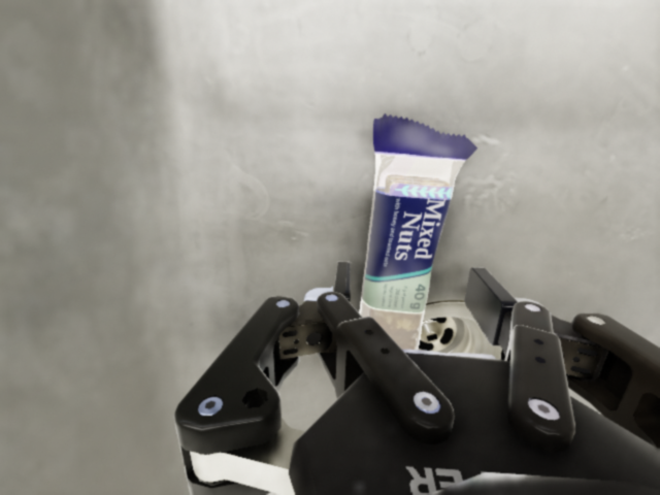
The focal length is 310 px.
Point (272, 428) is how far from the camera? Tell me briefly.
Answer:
Maybe 7.2 cm.
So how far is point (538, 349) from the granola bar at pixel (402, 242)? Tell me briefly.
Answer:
Straight line: 7.4 cm.
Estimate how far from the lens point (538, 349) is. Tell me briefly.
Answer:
About 8.7 cm.
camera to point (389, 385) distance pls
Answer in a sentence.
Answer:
It's roughly 7.4 cm from the lens.
